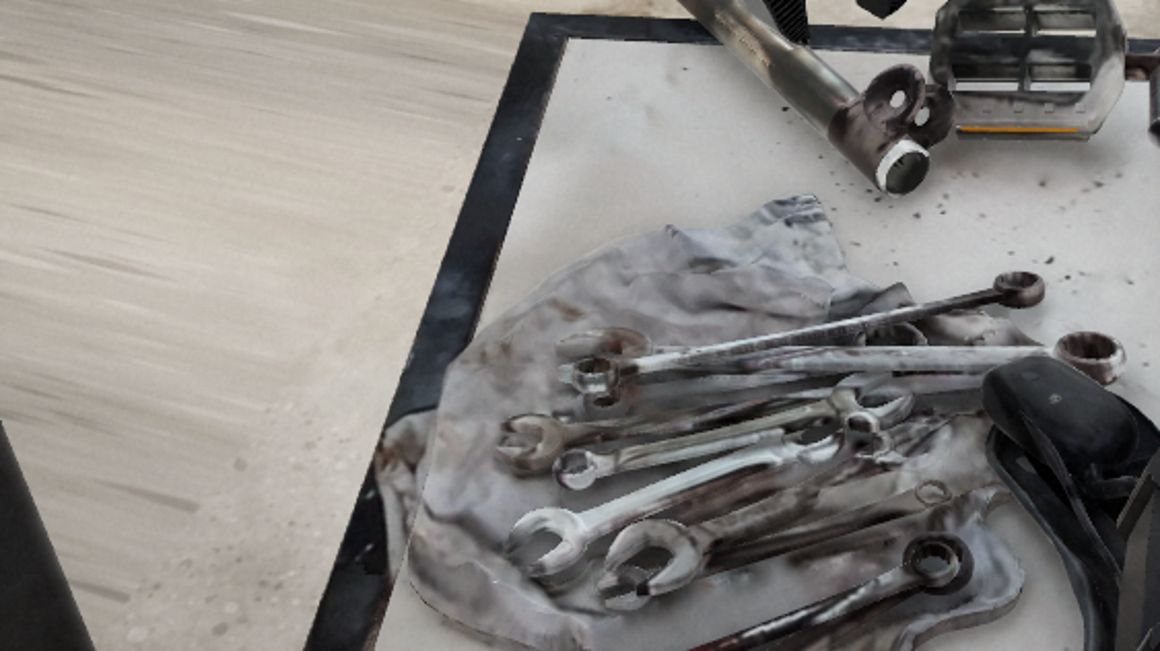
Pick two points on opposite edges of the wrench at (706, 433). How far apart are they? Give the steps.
True span ≈ 14.8 cm
Opposite edges: (554, 463), (916, 393)
Apparent span = √((916 − 554)² + (463 − 393)²) = 369 px
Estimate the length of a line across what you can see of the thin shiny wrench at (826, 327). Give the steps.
True span ≈ 21.1 cm
Opposite edges: (571, 379), (1046, 284)
Apparent span = √((1046 − 571)² + (379 − 284)²) = 484 px
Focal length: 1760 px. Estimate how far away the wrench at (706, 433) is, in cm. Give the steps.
Distance = focal length × true span / apparent span = 1760 × 14.8 / 369 = 70.6 cm
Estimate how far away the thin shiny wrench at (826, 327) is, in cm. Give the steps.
Distance = focal length × true span / apparent span = 1760 × 21.1 / 484 = 76.7 cm
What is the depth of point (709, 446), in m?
0.700
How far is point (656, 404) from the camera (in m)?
0.728
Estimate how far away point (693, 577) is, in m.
0.657
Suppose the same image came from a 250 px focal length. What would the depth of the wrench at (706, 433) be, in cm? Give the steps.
Distance = focal length × true span / apparent span = 250 × 14.8 / 369 = 10.0 cm
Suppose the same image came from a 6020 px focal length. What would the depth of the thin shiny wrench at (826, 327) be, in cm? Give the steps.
Distance = focal length × true span / apparent span = 6020 × 21.1 / 484 = 262.4 cm
